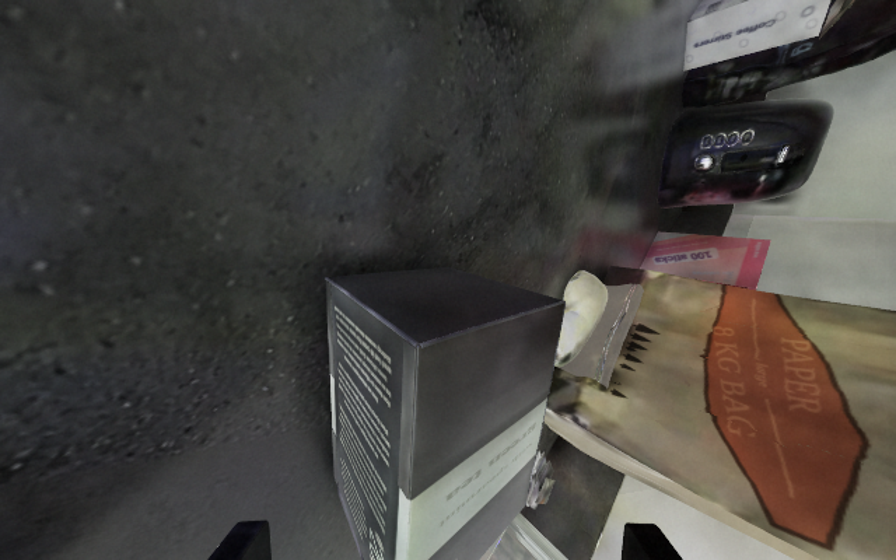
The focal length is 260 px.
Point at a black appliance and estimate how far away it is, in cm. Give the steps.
Pixel: (744, 160)
Edge pixels: (741, 103), (750, 201)
Apparent size = sqrt((750 - 741)**2 + (201 - 103)**2) = 98 px
Real size ~ 16.3 cm
Distance from the camera = focal length * real size / apparent size = 260 * 16.3 / 98 = 43.2 cm
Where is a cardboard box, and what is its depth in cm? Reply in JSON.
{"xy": [427, 406], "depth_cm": 7.8}
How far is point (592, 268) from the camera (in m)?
0.380
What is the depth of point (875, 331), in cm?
24.0
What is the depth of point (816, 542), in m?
0.169
